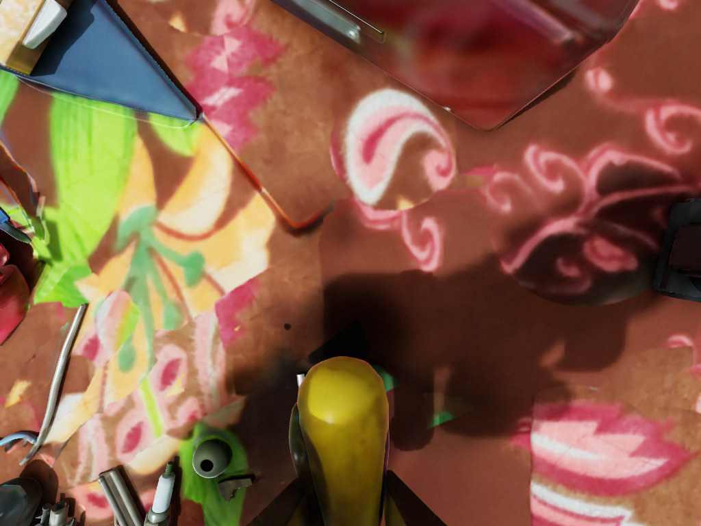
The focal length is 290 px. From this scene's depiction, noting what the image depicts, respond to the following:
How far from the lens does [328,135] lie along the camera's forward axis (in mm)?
192

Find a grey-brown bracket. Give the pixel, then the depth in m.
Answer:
(239, 482), 0.206 m

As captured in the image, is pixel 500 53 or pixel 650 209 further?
pixel 650 209

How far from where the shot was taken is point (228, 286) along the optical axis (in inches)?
7.83

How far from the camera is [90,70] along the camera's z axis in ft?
0.59

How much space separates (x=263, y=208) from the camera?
0.20 metres

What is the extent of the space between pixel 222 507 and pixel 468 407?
0.19 metres

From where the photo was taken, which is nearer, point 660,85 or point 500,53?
point 500,53

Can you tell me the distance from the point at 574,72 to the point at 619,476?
28.4 centimetres

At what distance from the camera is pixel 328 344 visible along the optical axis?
0.20 metres

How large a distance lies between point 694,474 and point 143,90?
18.22 inches

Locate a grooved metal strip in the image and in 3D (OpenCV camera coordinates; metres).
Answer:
[123, 513], at (-0.162, 0.178, 0.207)

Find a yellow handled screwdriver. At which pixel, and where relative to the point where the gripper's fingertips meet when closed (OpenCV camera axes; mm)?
(349, 442), offset (-1, -32, -28)

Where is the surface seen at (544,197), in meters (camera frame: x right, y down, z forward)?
(0.131, -0.044, 0.196)

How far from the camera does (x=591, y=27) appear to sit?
0.10 m

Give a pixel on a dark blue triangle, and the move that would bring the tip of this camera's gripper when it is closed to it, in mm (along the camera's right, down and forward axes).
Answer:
(88, 59), offset (-162, -217, 56)

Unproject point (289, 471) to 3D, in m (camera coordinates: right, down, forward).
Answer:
(-0.043, 0.150, 0.209)

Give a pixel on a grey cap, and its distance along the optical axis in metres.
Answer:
(207,448), 0.200 metres

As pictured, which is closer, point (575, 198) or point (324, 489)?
point (324, 489)

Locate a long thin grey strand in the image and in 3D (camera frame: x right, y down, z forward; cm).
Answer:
(59, 372), at (-19.8, 7.4, 19.8)

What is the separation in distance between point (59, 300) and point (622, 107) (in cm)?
39.9

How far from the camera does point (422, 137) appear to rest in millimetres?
192

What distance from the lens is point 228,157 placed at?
0.632 ft
